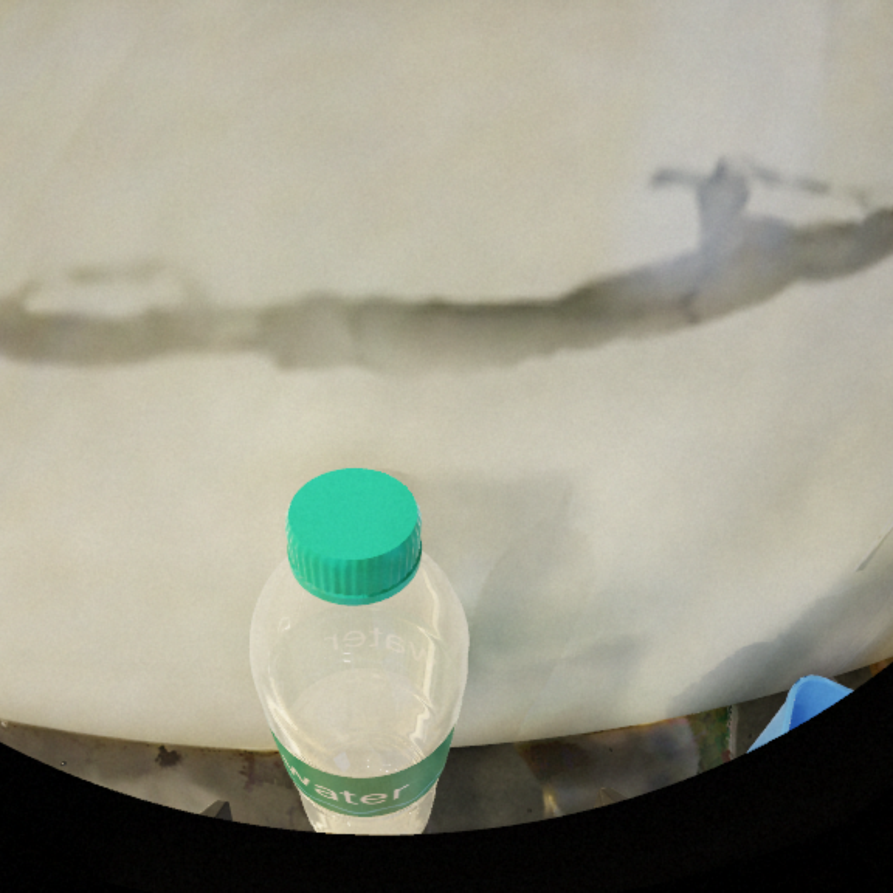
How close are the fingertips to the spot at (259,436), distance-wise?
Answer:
4.0in
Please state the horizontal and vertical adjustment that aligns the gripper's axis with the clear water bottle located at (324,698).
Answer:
0.8in to the left and 1.4in up
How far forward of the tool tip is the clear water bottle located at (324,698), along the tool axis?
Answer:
0.2in
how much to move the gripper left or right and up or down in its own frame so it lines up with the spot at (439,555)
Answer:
0.4in to the right and 1.9in up
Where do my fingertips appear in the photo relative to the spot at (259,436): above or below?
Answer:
Below
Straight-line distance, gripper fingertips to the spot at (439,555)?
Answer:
3.1in
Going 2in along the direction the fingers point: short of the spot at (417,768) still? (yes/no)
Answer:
No
